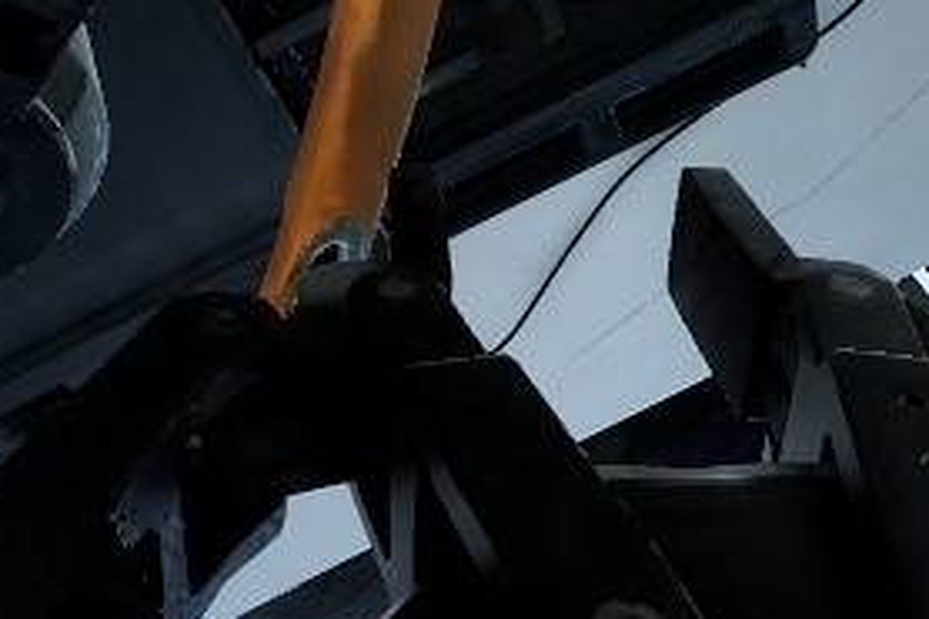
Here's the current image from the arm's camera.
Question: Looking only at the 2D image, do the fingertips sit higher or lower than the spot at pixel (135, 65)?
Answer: The fingertips are lower in the 2D image.

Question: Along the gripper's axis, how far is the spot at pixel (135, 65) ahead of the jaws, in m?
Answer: The spot at pixel (135, 65) is 0.307 m ahead.

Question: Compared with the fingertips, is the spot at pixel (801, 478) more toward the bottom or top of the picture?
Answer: The spot at pixel (801, 478) is closer to the bottom edge than the fingertips.

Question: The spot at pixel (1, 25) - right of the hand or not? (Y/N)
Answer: N

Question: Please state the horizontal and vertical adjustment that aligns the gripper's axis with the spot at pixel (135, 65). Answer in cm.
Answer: The alignment correction needed for the spot at pixel (135, 65) in the gripper's frame is 12.1 cm to the left and 6.7 cm down.

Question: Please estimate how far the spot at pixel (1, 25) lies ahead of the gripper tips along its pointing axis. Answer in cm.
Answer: Close to 18.5 cm.

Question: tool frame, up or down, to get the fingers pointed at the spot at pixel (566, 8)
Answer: To aim directly at the spot at pixel (566, 8), the end effector must shift, in its own frame, down.

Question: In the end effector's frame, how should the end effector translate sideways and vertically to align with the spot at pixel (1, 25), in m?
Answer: The in-plane displacement from the gripper axis to the spot at pixel (1, 25) amounts to 0.136 m to the left and 0.016 m down.

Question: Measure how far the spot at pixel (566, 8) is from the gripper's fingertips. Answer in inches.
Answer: The fingertips are 16.6 in from the spot at pixel (566, 8).

